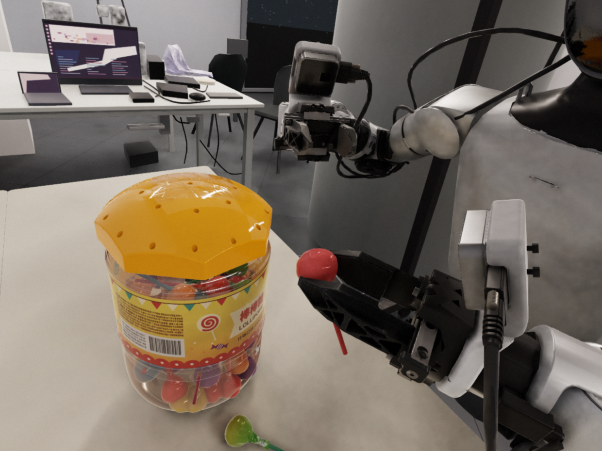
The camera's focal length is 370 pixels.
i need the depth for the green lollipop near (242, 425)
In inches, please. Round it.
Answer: That's 13 inches.
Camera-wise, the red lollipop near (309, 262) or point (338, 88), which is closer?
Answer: The red lollipop near (309, 262), it seems.
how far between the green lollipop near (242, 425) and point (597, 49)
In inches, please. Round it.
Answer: It comes to 17 inches.
